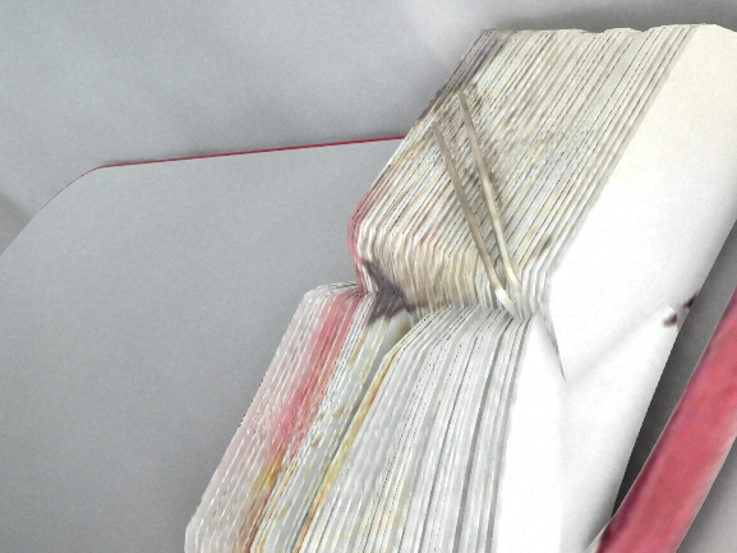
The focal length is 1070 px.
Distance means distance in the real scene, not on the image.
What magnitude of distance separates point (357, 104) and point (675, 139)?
0.504ft

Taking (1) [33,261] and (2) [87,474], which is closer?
(2) [87,474]

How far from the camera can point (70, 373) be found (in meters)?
0.366

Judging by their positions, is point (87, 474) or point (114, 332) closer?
point (87, 474)

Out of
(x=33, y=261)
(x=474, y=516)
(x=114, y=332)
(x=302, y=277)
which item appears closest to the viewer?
(x=474, y=516)

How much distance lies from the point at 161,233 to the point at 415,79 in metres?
0.137

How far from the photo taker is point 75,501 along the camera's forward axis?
0.304 metres

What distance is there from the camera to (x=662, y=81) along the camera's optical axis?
0.648ft

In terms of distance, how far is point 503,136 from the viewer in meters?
0.222

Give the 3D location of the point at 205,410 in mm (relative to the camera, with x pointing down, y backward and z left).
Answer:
(36, -292, 44)

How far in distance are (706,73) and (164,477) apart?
169 mm

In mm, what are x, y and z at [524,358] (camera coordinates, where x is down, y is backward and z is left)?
(13, -175, -26)

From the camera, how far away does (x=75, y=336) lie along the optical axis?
1.264 ft

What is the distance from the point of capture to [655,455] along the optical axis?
16.9 centimetres

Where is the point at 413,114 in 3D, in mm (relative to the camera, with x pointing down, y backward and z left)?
(-49, -321, -14)

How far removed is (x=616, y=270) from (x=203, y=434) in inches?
5.38

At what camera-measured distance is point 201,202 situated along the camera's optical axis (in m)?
0.396

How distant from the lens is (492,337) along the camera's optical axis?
7.25 inches

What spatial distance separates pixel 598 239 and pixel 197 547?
0.098 meters

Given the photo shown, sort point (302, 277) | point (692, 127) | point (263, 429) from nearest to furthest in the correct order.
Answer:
point (692, 127), point (263, 429), point (302, 277)

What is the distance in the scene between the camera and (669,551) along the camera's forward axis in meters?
0.163

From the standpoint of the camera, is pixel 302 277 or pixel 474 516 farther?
pixel 302 277
